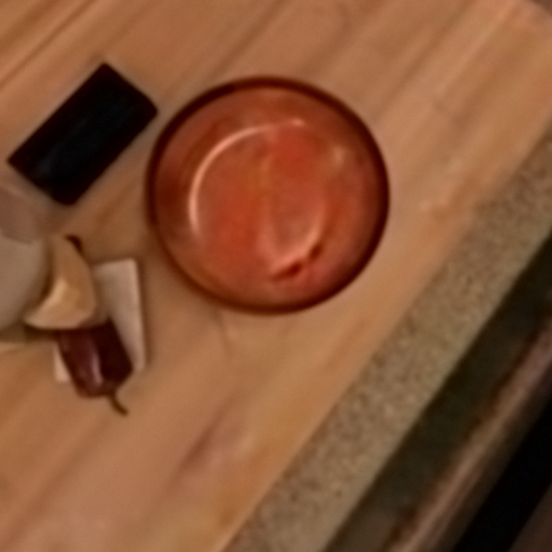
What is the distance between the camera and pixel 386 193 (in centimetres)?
26.3

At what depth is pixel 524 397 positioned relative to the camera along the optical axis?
0.81 metres

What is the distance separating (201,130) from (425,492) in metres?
0.88

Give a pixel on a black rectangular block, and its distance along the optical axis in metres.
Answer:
[122, 106], 0.268 metres

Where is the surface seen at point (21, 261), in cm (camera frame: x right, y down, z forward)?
(-11.4, -1.2, 14.0)

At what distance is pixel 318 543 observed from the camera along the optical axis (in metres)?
0.81

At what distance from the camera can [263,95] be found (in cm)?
26.9

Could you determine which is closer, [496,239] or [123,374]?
[123,374]

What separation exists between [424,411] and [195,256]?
716 mm

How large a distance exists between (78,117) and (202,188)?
132 mm

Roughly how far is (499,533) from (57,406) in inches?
32.07

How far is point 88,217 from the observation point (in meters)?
0.30

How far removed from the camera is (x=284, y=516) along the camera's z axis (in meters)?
0.80

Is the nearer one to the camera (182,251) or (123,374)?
(123,374)

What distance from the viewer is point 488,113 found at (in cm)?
31.2

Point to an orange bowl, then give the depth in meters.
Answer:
(255, 148), 0.294 meters

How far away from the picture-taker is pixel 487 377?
2.640ft

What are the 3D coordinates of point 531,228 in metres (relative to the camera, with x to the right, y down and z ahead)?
(0.617, -0.147, 0.790)

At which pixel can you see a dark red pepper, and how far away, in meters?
[82, 361], 0.242 meters
